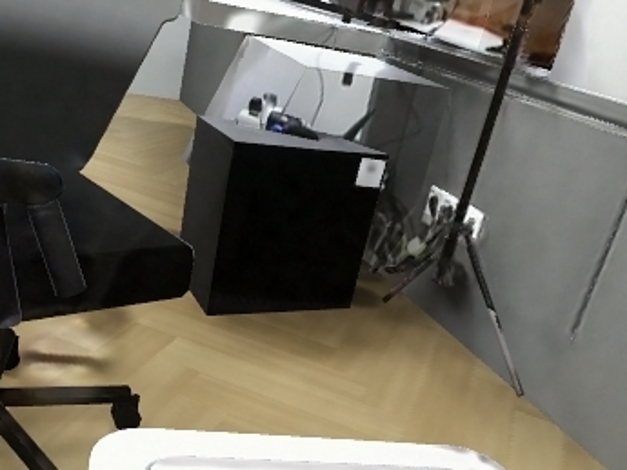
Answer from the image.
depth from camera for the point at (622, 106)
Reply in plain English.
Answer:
About 1.81 meters from the camera.
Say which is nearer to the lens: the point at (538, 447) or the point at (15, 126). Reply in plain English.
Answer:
Going with the point at (15, 126).
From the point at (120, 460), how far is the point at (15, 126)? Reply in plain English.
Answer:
0.99 meters or so.
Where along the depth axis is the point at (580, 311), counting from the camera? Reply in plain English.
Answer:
About 1.85 meters from the camera.
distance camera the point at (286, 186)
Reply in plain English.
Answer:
I'd estimate 1.99 meters.
